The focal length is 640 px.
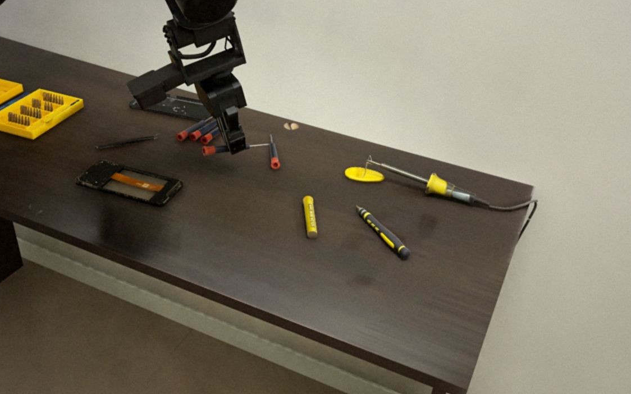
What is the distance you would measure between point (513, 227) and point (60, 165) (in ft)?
2.462

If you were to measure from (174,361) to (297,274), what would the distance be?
3.026 feet

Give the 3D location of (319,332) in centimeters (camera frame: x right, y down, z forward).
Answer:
(0.5, 17.0, 79.6)

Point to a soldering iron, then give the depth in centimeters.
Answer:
[446, 188], 105.0 centimeters

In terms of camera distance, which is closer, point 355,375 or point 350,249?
point 350,249

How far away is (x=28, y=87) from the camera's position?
1.291m

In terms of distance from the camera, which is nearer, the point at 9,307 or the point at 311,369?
the point at 311,369

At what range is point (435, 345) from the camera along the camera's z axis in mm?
792

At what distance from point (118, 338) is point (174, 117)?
2.546 feet

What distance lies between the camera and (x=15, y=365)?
1626 millimetres

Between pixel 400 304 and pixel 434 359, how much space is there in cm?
9.8

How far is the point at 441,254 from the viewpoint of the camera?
0.943m

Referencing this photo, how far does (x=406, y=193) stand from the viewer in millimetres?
1071

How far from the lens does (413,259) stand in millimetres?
929

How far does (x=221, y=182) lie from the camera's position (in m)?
1.059

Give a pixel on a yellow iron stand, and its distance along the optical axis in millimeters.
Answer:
(361, 173), 1104 millimeters

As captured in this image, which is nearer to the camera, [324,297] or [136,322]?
[324,297]

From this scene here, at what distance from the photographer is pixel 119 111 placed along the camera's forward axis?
1.234 meters

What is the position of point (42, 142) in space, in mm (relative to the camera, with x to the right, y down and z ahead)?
(-482, -97, 1121)
